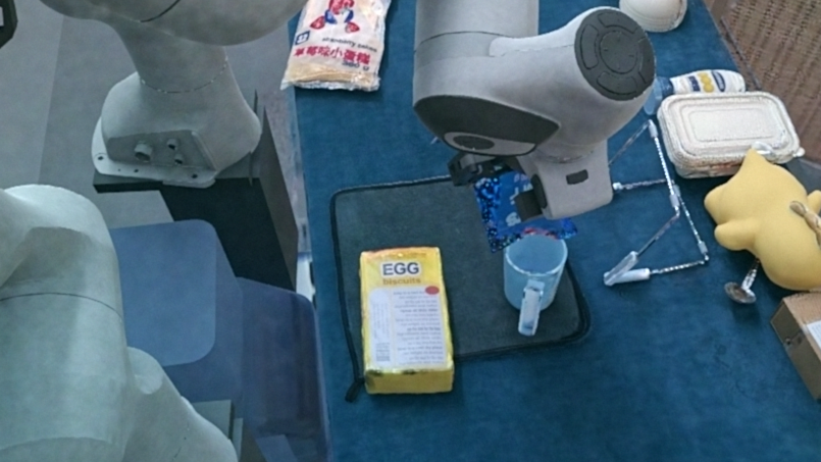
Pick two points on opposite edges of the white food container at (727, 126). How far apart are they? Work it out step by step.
Physical span ~ 18.5 cm
Endpoints: (667, 131), (791, 122)
Apparent span = sqrt((791 - 667)**2 + (131 - 122)**2) = 124 px
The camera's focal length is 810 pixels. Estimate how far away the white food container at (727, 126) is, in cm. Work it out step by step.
Depth = focal length * physical span / apparent span = 810 * 18.5 / 124 = 120.8 cm
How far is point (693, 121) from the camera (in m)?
1.164
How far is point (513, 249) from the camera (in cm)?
101.7
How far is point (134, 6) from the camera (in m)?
0.402
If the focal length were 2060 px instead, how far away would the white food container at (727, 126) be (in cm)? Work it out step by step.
Depth = focal length * physical span / apparent span = 2060 * 18.5 / 124 = 307.3 cm
